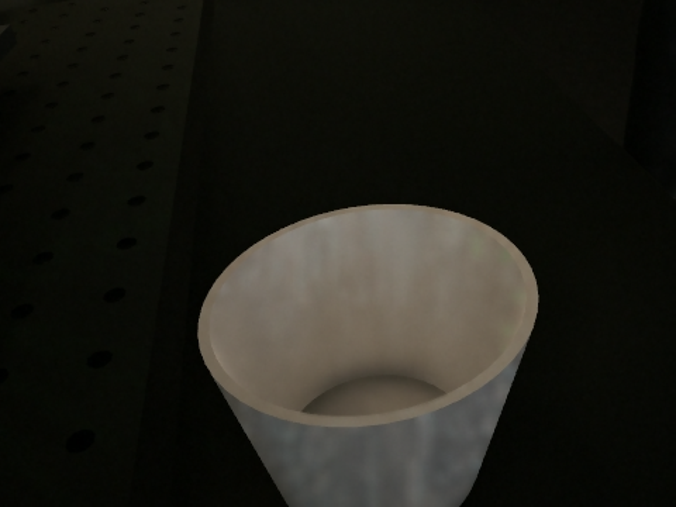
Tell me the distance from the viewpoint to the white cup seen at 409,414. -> 4.0 inches.
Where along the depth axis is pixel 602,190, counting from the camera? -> 8.8 inches.
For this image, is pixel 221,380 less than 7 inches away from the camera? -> Yes.
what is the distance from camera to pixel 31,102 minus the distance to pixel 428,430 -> 8.3 inches.
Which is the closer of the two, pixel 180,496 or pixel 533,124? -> Pixel 180,496.
